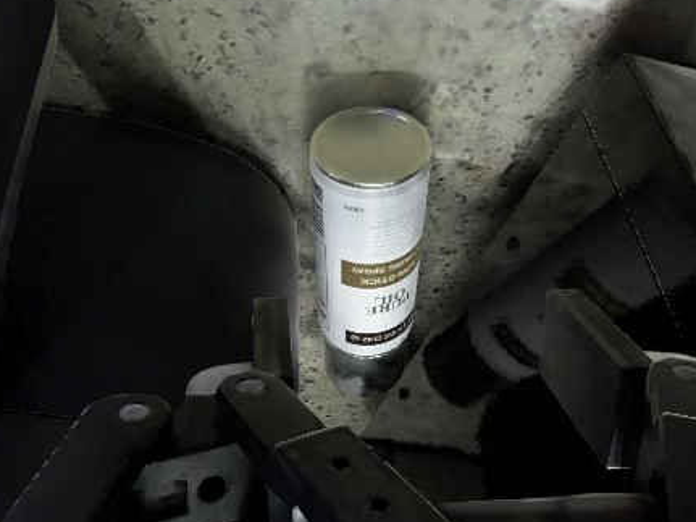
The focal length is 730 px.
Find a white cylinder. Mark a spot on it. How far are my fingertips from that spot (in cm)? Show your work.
Where the fingertips would meet: pixel (411, 326), depth ~ 17.0 cm
White cylinder: pixel (351, 209), depth ~ 30.5 cm
Ahead = object depth - fingertip depth = 30.5 - 17.0 = 13.5 cm
Right of the fingertips ~ -0.2 cm
Down from the fingertips ~ -3.9 cm
Distance = sqrt(ahead**2 + right**2 + down**2) = sqrt(13.5**2 + (-0.2)**2 + (-3.9)**2) = 14.1 cm
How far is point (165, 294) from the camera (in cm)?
26.7
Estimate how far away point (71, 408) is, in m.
0.229
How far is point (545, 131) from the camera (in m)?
0.339
